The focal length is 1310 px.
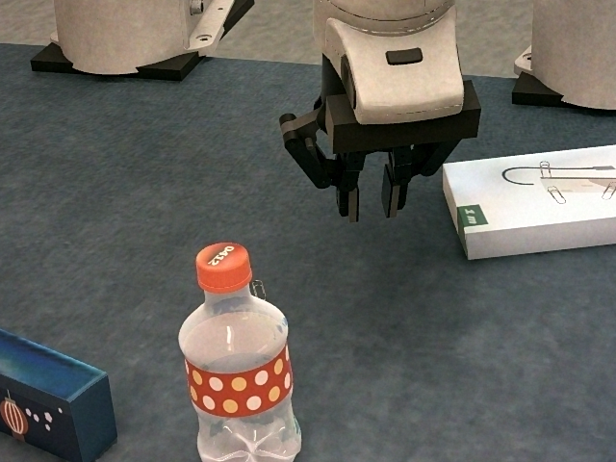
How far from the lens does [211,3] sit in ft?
4.67

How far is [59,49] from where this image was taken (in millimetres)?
1366

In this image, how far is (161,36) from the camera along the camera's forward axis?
4.297 ft

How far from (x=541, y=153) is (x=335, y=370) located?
0.29 m

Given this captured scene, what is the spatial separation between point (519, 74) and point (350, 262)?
1.089 ft

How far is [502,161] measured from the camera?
3.466ft

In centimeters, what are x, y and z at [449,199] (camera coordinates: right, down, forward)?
(11.2, -2.5, 103.8)

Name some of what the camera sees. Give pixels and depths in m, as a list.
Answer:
- clear bottle (218, 363): 0.728 m

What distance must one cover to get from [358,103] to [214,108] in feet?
1.64

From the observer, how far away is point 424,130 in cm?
79.4

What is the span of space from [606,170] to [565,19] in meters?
0.19

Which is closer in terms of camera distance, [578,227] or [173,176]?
[578,227]

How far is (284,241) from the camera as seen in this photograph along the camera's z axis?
40.51 inches

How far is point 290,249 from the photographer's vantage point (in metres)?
1.02

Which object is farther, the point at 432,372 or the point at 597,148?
the point at 597,148

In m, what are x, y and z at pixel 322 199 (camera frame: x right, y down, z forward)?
(0.012, -0.026, 1.079)

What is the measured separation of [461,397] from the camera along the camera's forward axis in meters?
0.85

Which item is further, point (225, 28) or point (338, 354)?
point (225, 28)
